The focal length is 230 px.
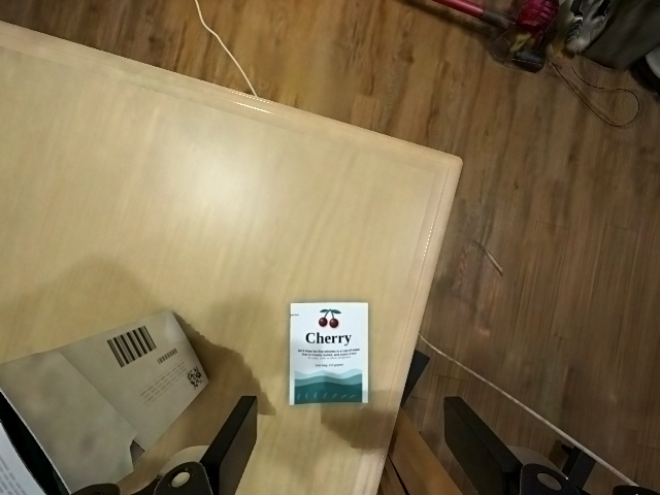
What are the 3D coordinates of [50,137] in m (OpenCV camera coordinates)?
(-0.238, -0.093, 0.194)

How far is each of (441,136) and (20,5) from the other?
6.015 ft

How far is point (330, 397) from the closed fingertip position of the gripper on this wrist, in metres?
0.085

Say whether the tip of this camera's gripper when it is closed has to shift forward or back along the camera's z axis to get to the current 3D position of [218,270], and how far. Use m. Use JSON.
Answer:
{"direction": "forward", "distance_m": 0.077}

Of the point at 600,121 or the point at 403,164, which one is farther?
the point at 600,121

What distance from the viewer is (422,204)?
8.01 inches

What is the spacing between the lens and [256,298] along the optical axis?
196mm

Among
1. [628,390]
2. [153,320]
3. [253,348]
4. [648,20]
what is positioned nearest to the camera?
[153,320]

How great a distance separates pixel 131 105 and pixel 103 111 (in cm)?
2.4

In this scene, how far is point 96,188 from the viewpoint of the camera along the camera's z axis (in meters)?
0.194

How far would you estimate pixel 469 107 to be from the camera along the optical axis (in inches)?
39.04

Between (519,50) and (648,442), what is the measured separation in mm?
1744

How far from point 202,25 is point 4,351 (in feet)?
4.307

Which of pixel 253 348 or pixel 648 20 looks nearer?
pixel 253 348

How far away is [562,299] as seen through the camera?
97.6 cm

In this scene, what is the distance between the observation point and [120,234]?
194mm

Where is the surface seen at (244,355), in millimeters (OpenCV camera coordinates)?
(-72, 91, 194)

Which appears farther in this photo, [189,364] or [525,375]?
[525,375]

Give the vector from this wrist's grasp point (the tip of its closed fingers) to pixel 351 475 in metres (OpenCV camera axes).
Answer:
(0.008, 0.114, 0.075)

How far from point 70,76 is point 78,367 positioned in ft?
0.797

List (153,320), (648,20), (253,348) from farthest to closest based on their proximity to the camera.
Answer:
(648,20), (253,348), (153,320)

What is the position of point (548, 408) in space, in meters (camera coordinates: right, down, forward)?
(0.913, 0.675, 0.959)

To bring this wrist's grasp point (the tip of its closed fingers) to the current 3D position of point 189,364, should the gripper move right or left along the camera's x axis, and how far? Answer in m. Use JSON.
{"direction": "left", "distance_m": 0.120}

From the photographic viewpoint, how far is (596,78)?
1015mm

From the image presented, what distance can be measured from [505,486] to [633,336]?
5.173 feet

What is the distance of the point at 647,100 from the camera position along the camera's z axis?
1.019 metres

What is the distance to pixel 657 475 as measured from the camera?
0.964 meters
